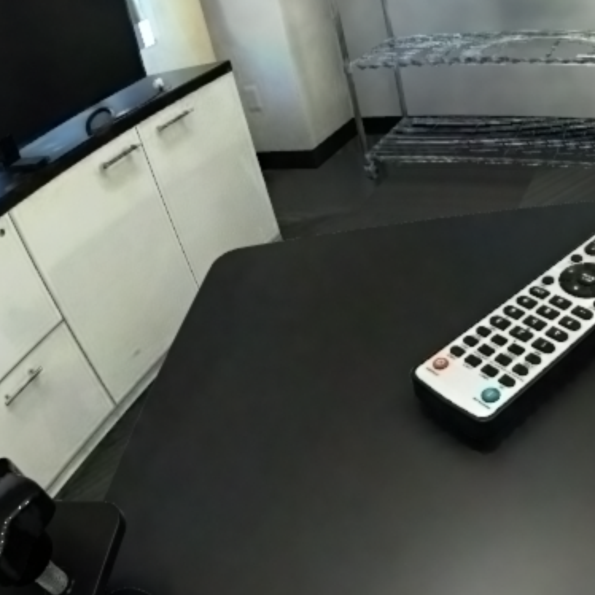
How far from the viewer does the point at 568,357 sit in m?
0.242

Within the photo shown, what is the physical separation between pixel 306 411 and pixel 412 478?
71 mm

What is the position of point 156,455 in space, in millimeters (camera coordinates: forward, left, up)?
(299, 75, -80)

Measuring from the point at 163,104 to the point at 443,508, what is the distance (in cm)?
165.8

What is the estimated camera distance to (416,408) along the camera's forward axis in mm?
272

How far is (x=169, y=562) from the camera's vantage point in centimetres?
24.2

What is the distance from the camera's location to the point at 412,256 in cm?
37.5

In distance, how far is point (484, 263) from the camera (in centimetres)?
34.8

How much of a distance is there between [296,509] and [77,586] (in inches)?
3.91

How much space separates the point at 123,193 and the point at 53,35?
512 mm

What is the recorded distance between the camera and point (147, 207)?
1.691 m

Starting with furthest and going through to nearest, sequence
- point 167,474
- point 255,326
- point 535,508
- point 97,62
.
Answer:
point 97,62, point 255,326, point 167,474, point 535,508

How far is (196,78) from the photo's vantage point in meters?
1.771

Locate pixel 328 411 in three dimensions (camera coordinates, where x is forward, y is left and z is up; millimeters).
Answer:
(288, -15, -55)

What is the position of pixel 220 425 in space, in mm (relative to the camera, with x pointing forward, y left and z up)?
(303, 41, -65)

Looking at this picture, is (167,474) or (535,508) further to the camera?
(167,474)

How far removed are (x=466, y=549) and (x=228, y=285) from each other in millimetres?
258

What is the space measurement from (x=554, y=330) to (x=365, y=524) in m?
0.121

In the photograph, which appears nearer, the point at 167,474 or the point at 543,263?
the point at 167,474

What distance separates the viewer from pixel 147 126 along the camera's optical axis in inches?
64.79

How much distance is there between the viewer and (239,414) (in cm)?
30.5

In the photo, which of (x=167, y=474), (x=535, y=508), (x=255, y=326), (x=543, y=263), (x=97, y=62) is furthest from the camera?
(x=97, y=62)
